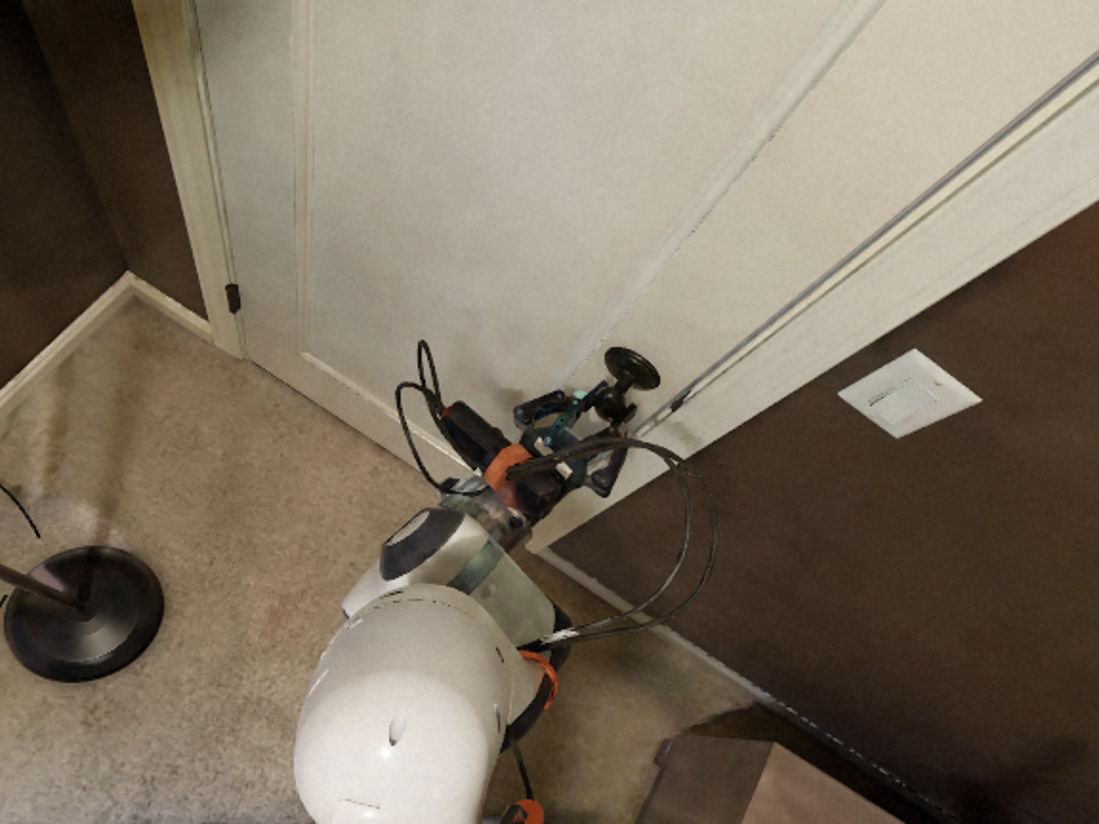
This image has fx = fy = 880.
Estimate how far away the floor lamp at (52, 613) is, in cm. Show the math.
Actual size ≈ 19.6 cm
Opposite edges: (49, 679), (55, 555)
Apparent size = √((55 − 49)² + (679 − 555)²) = 124 px
Depth = focal length × actual size / apparent size = 880 × 19.6 / 124 = 139.1 cm
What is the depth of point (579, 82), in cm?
68.1
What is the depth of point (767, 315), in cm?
78.5
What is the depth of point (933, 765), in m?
1.67
